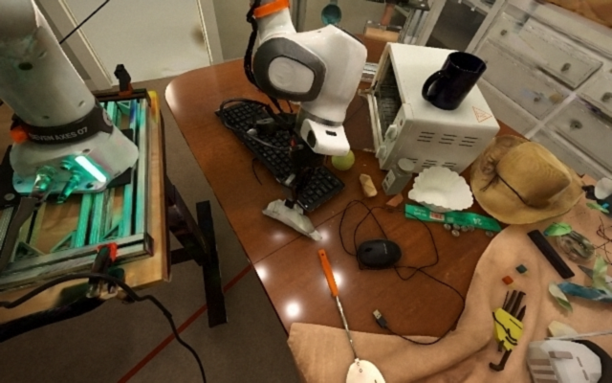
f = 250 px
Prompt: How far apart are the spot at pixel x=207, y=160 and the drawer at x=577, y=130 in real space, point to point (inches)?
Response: 80.2 in

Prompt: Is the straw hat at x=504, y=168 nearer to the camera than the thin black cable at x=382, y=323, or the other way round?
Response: The thin black cable

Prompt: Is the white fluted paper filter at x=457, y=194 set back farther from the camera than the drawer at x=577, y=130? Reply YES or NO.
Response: NO

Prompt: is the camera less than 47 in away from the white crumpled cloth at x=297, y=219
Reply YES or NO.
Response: YES

